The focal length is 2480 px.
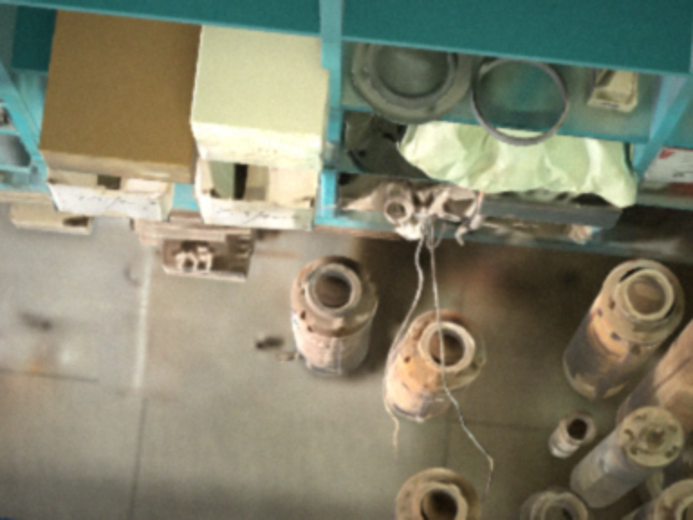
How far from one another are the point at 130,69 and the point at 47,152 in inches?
5.84

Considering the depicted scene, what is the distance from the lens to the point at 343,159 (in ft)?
11.812

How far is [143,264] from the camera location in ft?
14.211

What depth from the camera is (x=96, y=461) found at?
4.274m

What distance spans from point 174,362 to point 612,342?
2.989 feet

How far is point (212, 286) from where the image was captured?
4.325 metres

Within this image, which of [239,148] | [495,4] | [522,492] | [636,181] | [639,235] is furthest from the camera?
[522,492]

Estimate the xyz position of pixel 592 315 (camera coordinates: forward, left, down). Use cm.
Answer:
(378.0, -37.6, 8.4)

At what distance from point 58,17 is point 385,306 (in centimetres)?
131.1

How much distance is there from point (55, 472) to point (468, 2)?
1.666 metres

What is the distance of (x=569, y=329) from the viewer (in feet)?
14.154

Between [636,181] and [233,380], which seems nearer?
[636,181]

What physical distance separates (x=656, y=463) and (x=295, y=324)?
2.171 ft

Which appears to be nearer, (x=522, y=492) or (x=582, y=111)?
(x=582, y=111)

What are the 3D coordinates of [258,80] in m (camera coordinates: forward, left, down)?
(3.030, 0.107, -0.219)

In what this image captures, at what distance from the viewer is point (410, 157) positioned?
3.445 m

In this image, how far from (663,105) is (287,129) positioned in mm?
483

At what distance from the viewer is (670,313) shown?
3.558 metres

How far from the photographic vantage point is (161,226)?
13.642ft

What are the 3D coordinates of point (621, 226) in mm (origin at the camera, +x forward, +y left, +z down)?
(4008, -445, -54)

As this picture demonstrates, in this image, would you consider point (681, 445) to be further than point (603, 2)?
Yes

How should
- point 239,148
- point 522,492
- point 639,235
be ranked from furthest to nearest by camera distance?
point 522,492 > point 639,235 > point 239,148

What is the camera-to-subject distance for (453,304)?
432.1cm
